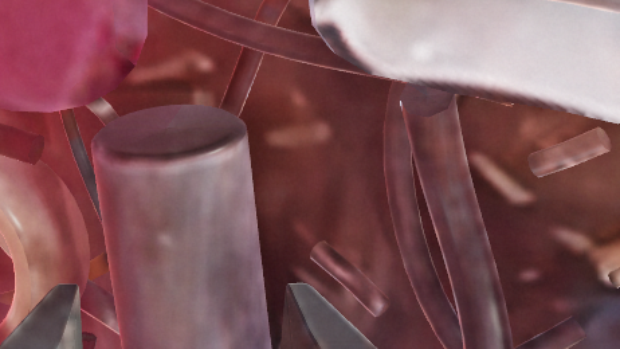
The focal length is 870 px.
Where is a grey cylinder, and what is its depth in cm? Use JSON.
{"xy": [208, 222], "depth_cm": 11.7}
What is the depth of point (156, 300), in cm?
12.0
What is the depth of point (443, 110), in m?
0.099
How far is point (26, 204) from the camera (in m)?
0.130
